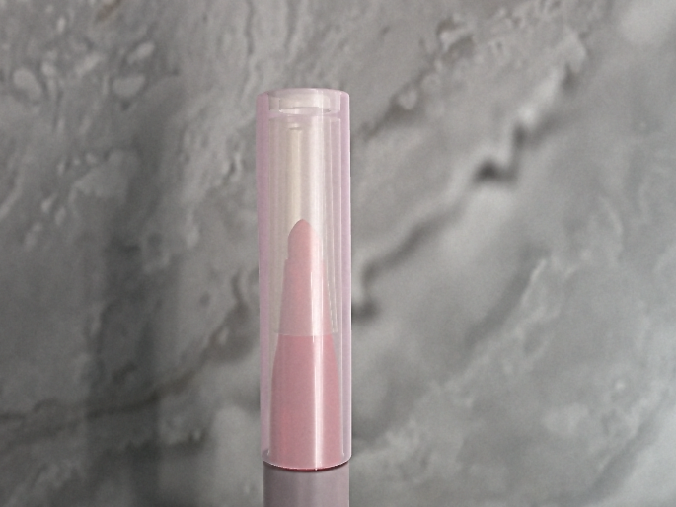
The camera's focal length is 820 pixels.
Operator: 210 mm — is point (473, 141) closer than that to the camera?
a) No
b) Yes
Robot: b) Yes
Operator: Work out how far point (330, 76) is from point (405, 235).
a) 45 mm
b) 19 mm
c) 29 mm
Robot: c) 29 mm
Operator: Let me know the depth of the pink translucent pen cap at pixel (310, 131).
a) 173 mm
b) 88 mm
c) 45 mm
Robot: b) 88 mm
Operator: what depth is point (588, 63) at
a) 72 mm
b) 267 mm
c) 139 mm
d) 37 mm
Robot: c) 139 mm
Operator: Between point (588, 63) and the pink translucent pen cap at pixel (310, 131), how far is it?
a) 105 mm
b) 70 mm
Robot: b) 70 mm
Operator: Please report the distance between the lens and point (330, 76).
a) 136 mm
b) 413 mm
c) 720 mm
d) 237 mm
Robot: a) 136 mm
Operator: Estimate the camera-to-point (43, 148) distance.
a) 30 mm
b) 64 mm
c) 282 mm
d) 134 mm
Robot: d) 134 mm
